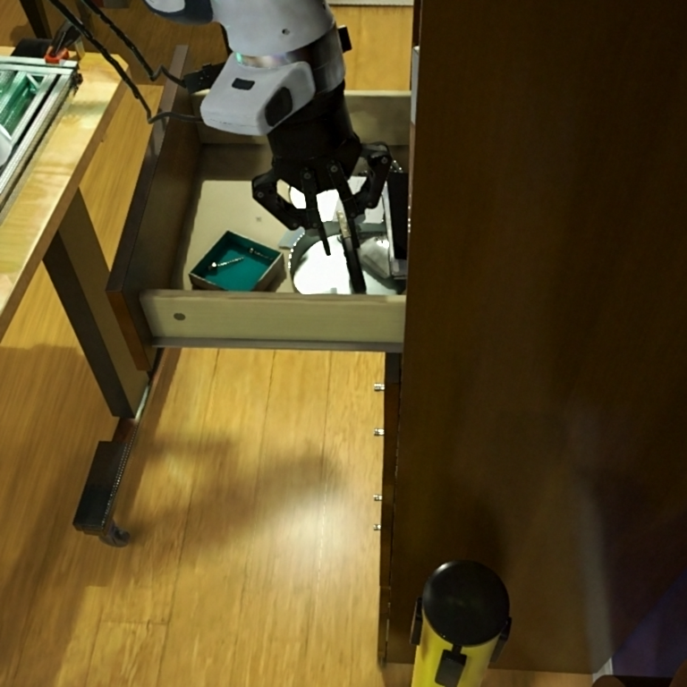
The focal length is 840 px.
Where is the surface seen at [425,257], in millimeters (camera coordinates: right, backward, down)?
(63, -646, -66)

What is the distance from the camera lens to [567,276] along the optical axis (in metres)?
0.65

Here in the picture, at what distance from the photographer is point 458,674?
64.8 cm

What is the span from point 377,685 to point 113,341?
2.679 ft

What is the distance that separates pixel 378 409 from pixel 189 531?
19.61 inches

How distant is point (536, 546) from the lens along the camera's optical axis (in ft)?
3.57

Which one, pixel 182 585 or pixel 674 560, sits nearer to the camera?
pixel 674 560

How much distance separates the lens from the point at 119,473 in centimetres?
169.7

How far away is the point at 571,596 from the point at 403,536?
1.038 feet

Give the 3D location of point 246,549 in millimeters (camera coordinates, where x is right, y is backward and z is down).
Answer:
(-200, -1730, 425)

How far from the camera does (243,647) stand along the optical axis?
1615 millimetres

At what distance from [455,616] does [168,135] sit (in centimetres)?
53.8

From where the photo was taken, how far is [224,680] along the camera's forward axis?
5.186 feet

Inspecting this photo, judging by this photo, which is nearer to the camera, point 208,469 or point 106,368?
point 106,368

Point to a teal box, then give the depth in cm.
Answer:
(236, 247), 89.3 cm

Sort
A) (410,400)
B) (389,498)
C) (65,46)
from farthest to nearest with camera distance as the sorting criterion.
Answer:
(65,46), (389,498), (410,400)

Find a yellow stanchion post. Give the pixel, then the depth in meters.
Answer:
(453, 644), 0.613 meters

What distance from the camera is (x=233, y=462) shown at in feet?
6.07

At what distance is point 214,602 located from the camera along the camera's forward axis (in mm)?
1668
